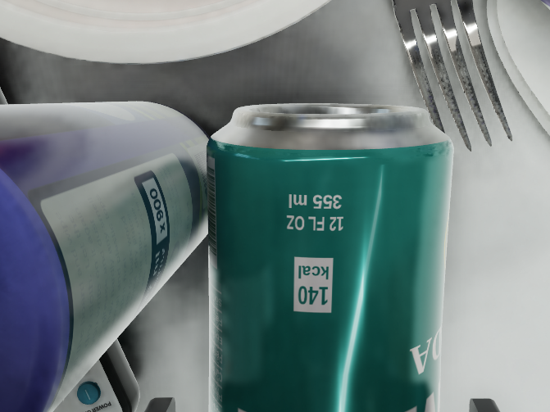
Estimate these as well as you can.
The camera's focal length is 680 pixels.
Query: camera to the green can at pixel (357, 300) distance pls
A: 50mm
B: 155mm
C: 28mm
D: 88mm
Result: B
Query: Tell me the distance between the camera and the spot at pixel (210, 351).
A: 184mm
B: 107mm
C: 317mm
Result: A
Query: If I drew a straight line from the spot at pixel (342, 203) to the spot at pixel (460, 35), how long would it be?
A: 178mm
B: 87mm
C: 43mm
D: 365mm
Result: B
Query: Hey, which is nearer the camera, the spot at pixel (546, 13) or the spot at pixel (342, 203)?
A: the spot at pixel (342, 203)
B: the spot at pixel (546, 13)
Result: A
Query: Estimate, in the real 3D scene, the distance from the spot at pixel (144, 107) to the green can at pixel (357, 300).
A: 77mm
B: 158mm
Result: A
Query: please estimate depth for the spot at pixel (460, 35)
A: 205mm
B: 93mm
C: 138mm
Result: A
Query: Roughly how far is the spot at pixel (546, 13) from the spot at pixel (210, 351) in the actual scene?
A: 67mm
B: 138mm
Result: B
